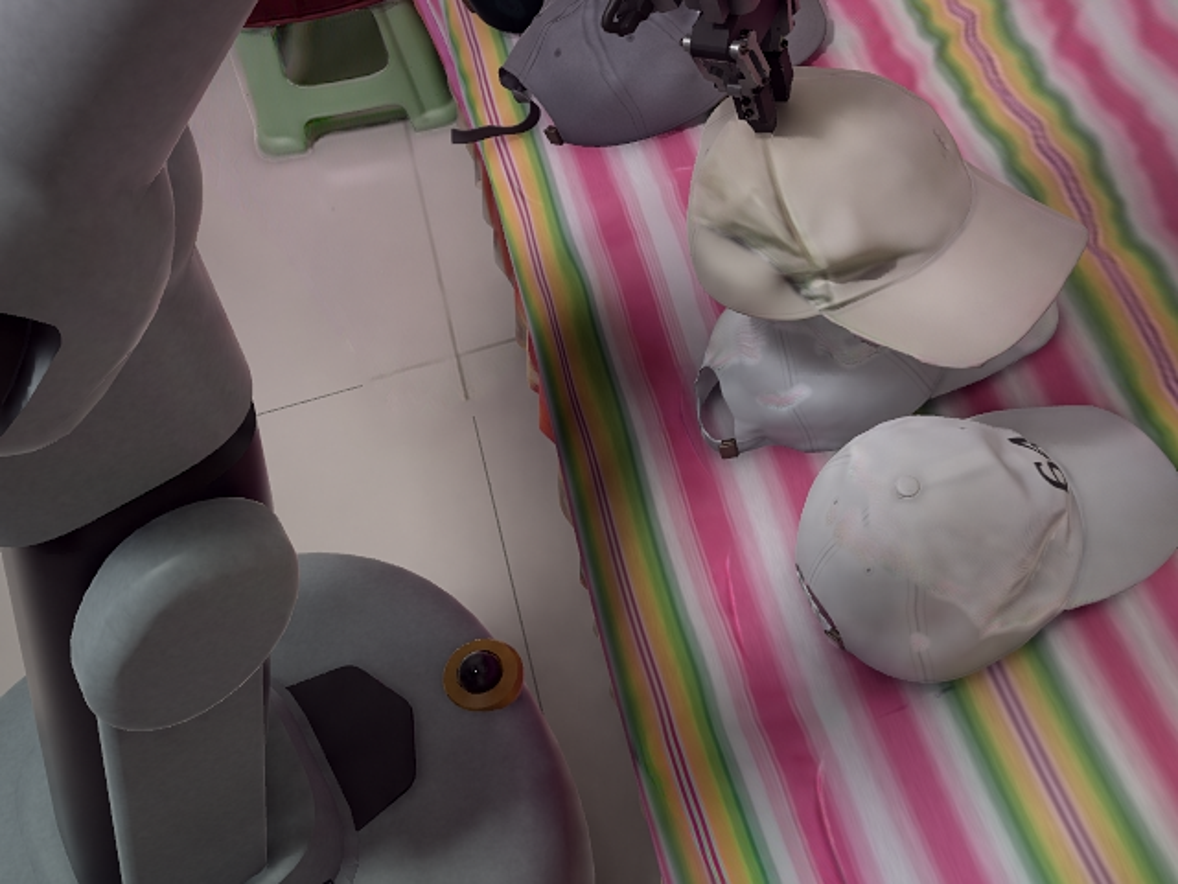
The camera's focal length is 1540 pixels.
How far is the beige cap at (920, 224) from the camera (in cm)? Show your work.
True size ~ 24.8 cm
Edge pixels: (695, 163), (1074, 266)
Apparent size = sqrt((1074 - 695)**2 + (266 - 163)**2) = 393 px
Depth = focal length * true size / apparent size = 1540 * 24.8 / 393 = 97.2 cm
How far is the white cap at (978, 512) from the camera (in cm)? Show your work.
True size ~ 15.8 cm
Edge pixels: (926, 416), (1041, 627)
Apparent size = sqrt((1041 - 926)**2 + (627 - 416)**2) = 240 px
Depth = focal length * true size / apparent size = 1540 * 15.8 / 240 = 101.4 cm
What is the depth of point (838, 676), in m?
1.052
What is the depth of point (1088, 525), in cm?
103.9
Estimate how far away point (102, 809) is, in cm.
108.9
